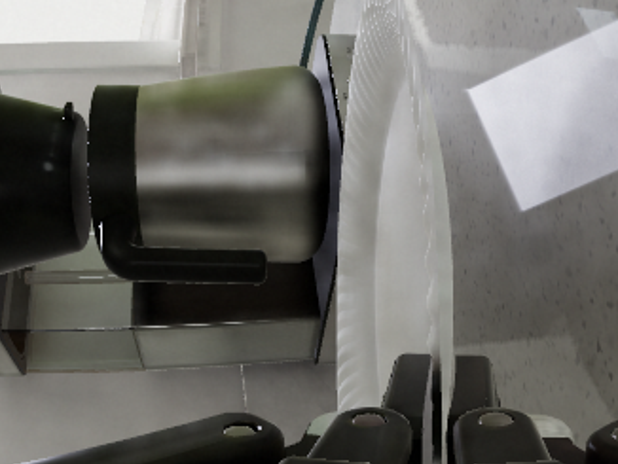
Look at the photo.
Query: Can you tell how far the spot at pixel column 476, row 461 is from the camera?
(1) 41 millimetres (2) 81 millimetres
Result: 2
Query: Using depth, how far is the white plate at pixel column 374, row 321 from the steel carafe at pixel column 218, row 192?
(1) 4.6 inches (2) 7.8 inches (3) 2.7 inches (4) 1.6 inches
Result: 2
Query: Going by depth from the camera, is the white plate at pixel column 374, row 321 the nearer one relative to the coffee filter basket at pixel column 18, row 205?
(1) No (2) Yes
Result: 2
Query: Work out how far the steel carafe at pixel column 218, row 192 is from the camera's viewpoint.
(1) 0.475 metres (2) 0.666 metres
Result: 1
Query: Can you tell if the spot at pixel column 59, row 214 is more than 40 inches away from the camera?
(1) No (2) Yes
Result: 1
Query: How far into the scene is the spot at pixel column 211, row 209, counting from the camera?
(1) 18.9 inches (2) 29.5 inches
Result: 1
